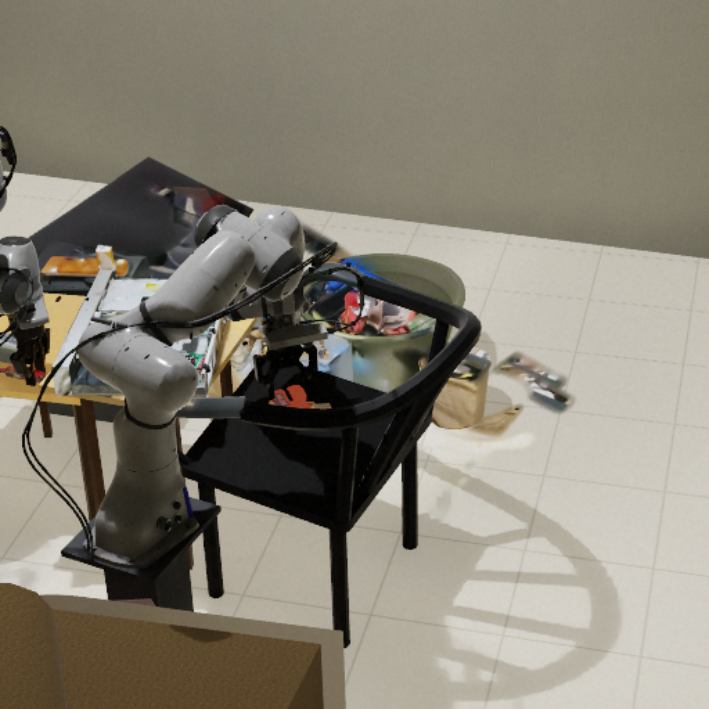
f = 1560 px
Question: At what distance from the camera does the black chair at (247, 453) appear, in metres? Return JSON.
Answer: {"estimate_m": 3.31}

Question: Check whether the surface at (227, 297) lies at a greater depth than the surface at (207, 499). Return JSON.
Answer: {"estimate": false}

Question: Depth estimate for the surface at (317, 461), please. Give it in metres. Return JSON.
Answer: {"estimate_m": 3.28}

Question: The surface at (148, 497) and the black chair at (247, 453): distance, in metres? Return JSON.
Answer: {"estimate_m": 0.53}

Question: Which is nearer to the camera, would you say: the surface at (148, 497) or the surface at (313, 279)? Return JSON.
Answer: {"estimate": "surface at (148, 497)"}

